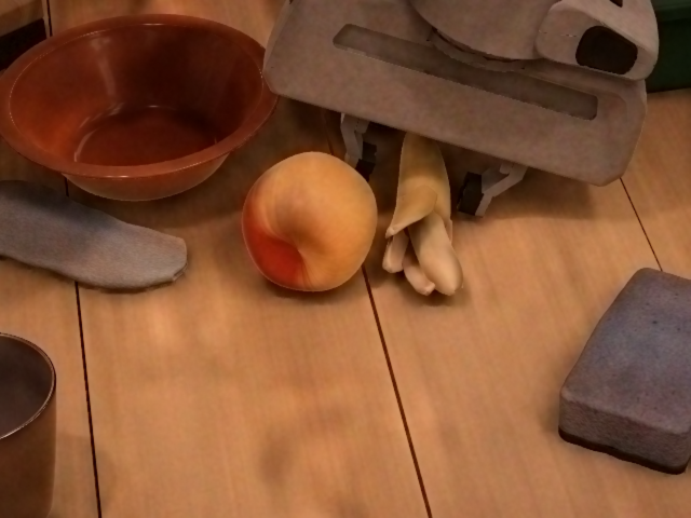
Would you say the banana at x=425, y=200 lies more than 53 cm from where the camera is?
yep

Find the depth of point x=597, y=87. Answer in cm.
104.2

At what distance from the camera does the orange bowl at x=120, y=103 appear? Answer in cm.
121.2

